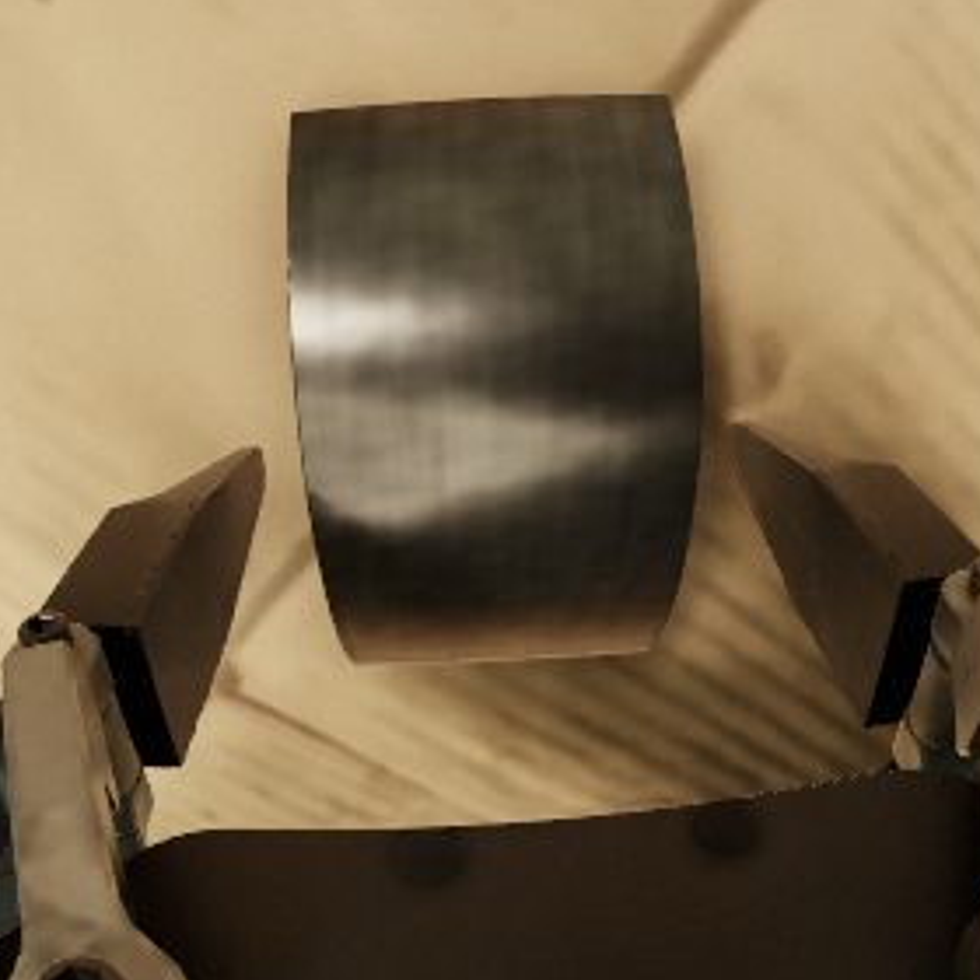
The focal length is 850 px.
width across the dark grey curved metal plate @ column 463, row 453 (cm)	6
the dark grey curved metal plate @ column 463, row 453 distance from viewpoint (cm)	13
